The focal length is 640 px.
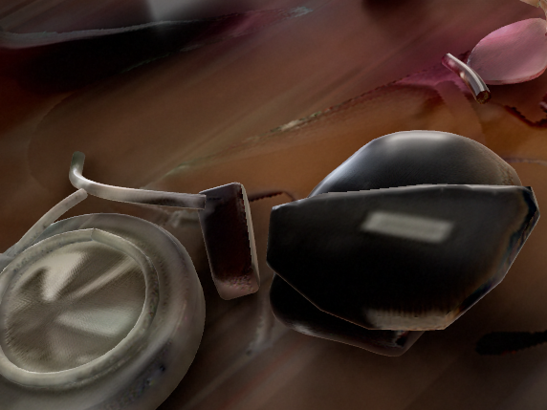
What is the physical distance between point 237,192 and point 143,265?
0.124ft

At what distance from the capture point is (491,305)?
0.171 metres

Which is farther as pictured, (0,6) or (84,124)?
(0,6)

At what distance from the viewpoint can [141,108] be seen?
0.245 meters

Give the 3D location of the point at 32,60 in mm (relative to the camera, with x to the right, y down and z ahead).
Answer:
(-105, -63, 277)

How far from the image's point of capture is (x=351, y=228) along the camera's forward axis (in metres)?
0.145

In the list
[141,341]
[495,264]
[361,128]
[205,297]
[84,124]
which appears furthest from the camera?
[84,124]

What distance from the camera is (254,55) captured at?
0.840 feet

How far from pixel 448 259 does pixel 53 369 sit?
0.098 metres

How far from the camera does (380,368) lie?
0.539ft

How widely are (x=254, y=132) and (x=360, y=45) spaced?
2.34 inches

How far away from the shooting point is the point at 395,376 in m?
0.162

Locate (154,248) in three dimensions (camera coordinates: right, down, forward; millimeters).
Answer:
(-33, 12, 176)

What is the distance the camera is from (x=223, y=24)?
0.897ft

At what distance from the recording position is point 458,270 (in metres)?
0.134

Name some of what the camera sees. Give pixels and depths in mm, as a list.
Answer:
- pink sunglasses [518,50]: 222 mm
- round silver disc [138,299]: 166 mm

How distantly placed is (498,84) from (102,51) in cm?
16.2

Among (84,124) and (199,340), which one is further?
(84,124)
